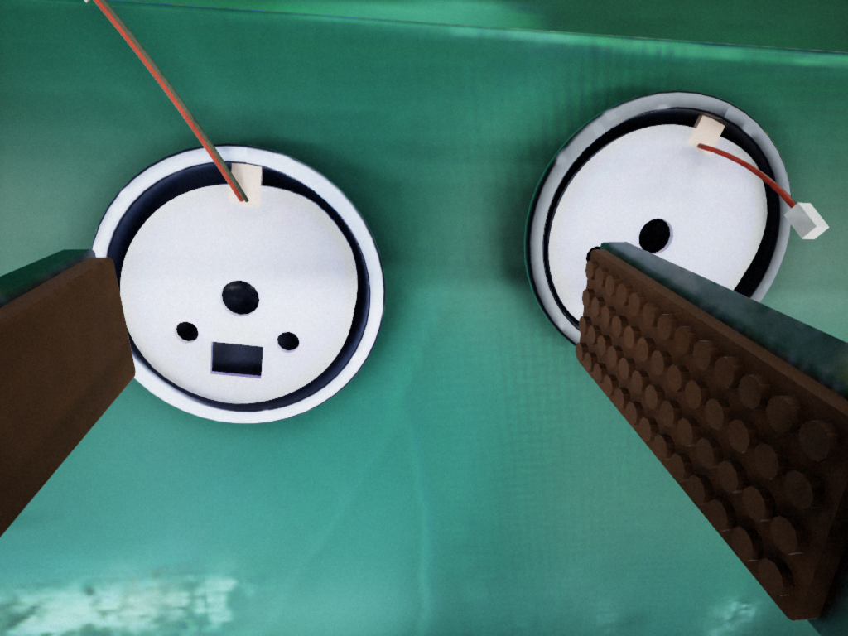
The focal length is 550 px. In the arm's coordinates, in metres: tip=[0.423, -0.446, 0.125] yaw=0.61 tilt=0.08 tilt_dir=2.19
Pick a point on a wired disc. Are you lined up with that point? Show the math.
Wired disc: pixel (720, 227)
Going straight down, the gripper lands at: (362, 256)
Gap right in the image ≈ 0.090 m
Gap up in the image ≈ 0.007 m
Image right, in the arm's axes = (cos(yaw), sin(yaw)) = (cos(0.61), sin(0.61)) = (0.820, 0.573)
Image up, in the arm's axes = (-sin(yaw), cos(yaw)) = (-0.573, 0.820)
Move = gap right × image right + gap up × image up = 0.090 × (0.820, 0.573) + 0.007 × (-0.573, 0.820) = (0.070, 0.057) m
Target = tip + move = (0.423, -0.446) + (0.070, 0.057) = (0.493, -0.389) m
Length of the move = √(0.070² + 0.057²) = 0.090 m
Lined up (within 0.02 m)? 0.090 ≥ 0.02, so no
